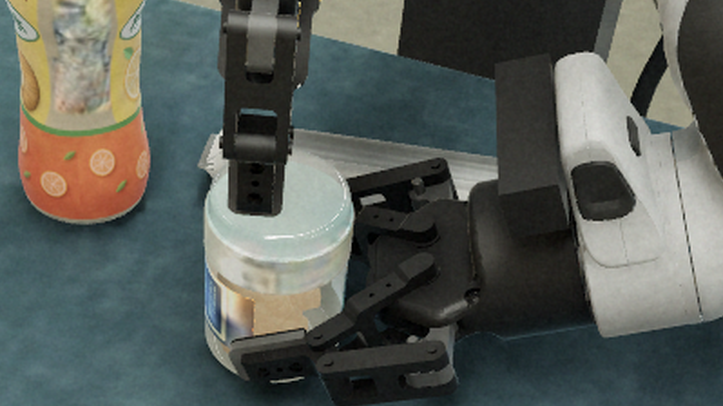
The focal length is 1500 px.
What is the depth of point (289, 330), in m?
0.688
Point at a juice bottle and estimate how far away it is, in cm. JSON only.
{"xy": [67, 165], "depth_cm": 75.5}
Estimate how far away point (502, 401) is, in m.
0.737
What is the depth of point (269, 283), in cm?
66.6
